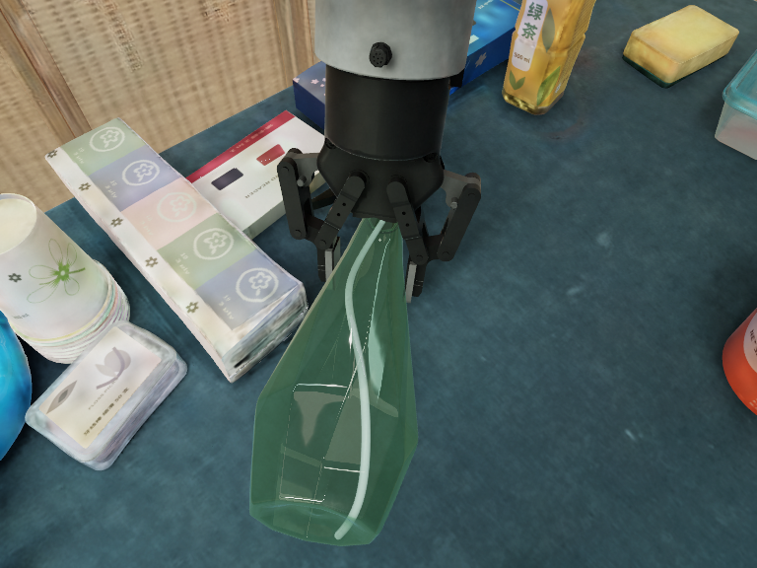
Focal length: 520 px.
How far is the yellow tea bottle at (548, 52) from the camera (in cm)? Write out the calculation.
Actual size ≈ 6.8 cm
Edge pixels: (511, 42), (575, 60)
Size in pixels = sqrt((575 - 511)^2 + (60 - 42)^2) = 66 px
Depth = focal length * actual size / size in pixels = 520 * 6.8 / 66 = 53.6 cm
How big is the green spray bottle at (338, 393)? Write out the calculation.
Actual size ≈ 19.6 cm
Edge pixels: (328, 544), (348, 244)
Size in pixels = sqrt((348 - 328)^2 + (544 - 244)^2) = 301 px
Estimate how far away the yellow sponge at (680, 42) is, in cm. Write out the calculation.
Actual size ≈ 11.2 cm
Edge pixels: (634, 68), (721, 20)
Size in pixels = sqrt((721 - 634)^2 + (68 - 20)^2) = 99 px
Depth = focal length * actual size / size in pixels = 520 * 11.2 / 99 = 58.8 cm
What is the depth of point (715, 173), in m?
0.51
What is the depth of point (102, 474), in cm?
35.5
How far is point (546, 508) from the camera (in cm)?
34.5
